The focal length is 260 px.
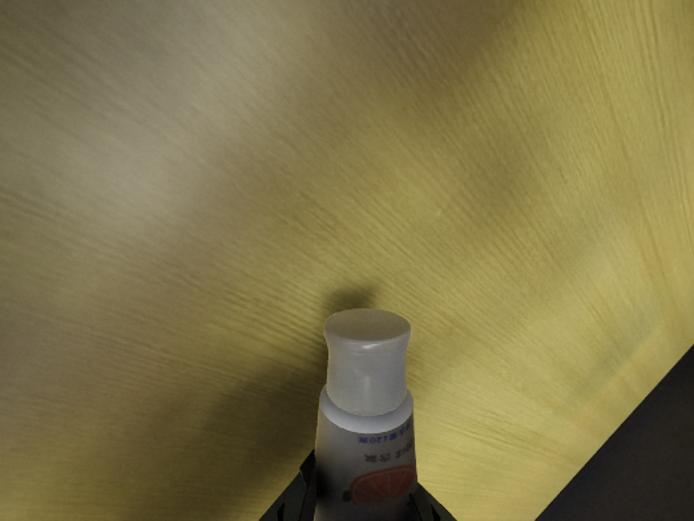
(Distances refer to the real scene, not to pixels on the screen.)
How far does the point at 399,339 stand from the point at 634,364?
435mm

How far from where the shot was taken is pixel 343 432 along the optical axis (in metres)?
0.09

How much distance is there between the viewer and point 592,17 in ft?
0.42

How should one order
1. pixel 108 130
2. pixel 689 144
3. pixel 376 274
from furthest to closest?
pixel 689 144 → pixel 376 274 → pixel 108 130

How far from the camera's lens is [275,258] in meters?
0.13

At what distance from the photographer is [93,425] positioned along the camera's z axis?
0.427 feet

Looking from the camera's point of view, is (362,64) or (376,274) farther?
(376,274)

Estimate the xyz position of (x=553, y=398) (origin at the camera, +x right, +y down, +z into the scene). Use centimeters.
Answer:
(22.3, 14.6, 28.2)

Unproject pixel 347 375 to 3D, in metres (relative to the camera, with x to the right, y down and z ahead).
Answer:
(0.001, 0.036, 0.085)

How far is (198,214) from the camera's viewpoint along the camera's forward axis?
10.9 centimetres

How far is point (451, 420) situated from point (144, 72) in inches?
11.55

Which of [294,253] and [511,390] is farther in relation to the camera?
[511,390]

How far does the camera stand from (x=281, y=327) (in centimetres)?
14.2

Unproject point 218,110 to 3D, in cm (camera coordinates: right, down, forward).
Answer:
(-4.8, -5.7, 9.7)

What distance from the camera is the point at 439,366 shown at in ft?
0.65

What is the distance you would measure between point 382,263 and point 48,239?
0.14 meters

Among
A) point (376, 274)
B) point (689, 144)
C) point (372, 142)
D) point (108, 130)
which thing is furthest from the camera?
point (689, 144)

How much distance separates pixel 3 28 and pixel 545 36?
0.696 ft

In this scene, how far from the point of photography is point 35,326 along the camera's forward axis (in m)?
0.11

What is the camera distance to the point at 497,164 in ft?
0.48

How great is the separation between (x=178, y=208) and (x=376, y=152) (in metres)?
0.09

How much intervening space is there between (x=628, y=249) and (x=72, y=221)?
0.37 meters

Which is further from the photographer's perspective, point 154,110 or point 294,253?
point 294,253
